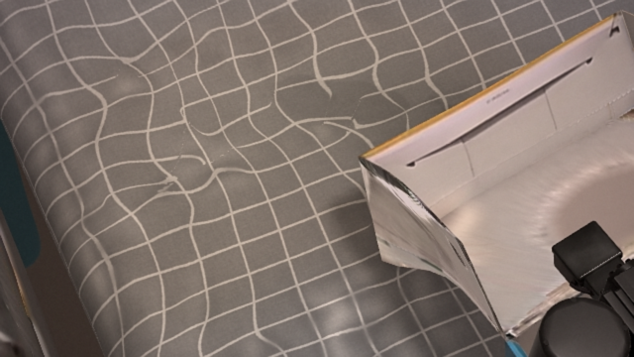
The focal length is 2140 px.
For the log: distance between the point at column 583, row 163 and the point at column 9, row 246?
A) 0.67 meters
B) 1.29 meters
A

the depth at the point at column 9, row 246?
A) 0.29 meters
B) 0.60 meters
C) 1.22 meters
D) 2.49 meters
D

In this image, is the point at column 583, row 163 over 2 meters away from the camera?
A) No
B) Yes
B

